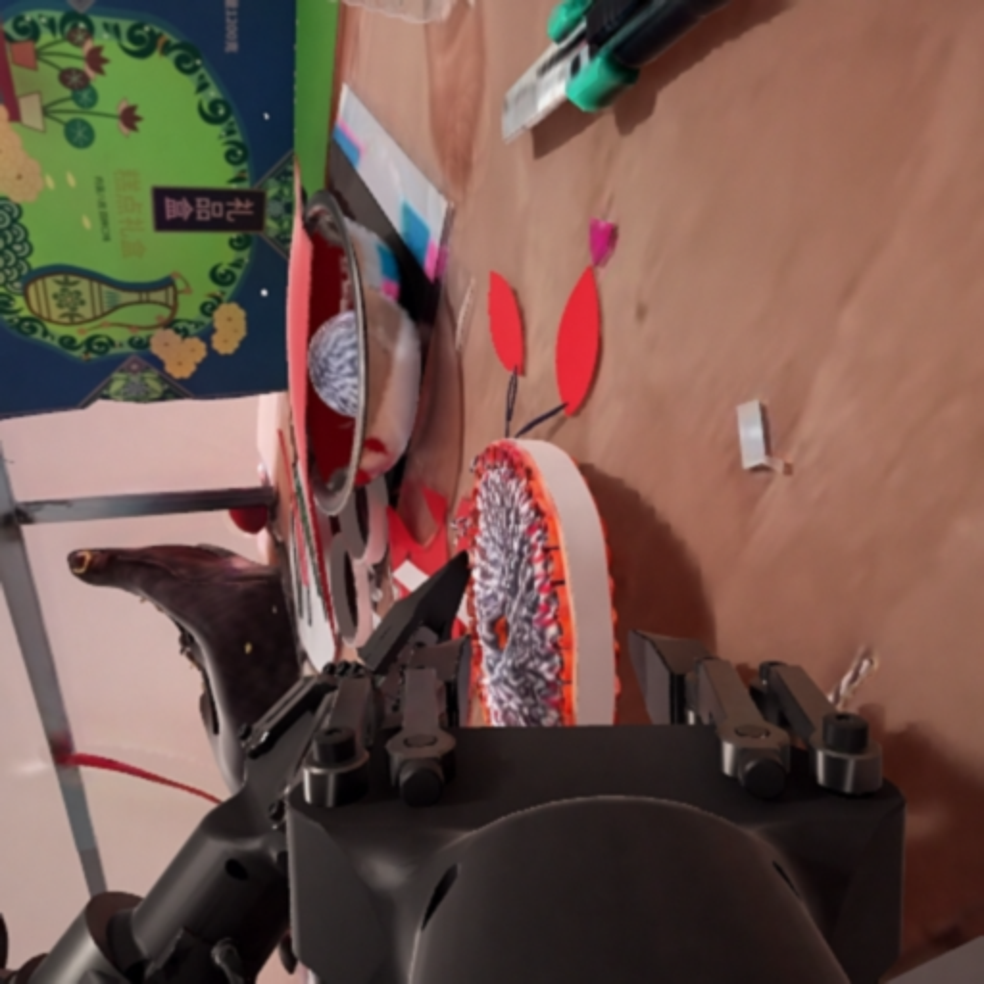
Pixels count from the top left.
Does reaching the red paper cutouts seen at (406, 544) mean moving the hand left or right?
left
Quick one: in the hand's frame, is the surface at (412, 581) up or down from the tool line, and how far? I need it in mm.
22 down
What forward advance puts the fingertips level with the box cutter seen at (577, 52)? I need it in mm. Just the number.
17
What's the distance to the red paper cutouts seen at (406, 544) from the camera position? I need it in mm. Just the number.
440
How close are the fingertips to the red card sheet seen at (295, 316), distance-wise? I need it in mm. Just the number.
284
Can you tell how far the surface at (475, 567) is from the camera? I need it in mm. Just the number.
299
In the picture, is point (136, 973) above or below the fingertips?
below
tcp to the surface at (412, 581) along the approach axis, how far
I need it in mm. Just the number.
185
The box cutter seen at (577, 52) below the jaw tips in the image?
no
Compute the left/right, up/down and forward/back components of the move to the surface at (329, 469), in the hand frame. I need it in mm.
120 left, then 37 up, then 229 forward
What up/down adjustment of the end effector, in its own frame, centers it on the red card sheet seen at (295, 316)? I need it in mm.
126 up
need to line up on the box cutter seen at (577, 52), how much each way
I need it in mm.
8 right, then 178 up
